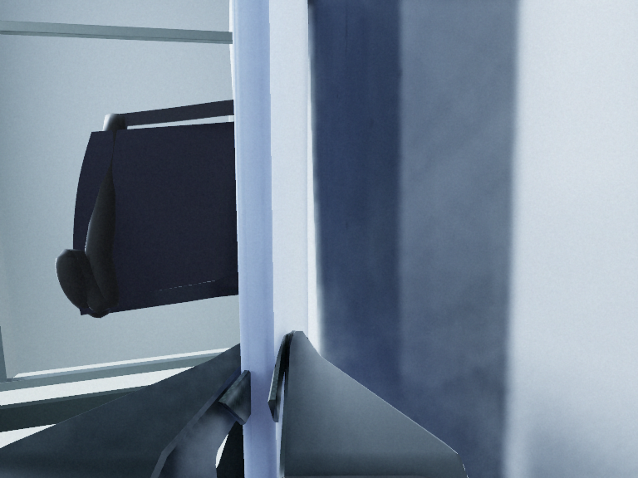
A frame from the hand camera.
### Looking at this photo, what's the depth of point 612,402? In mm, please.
77 mm

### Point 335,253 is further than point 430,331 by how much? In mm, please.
117 mm

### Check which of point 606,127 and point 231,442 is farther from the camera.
point 231,442

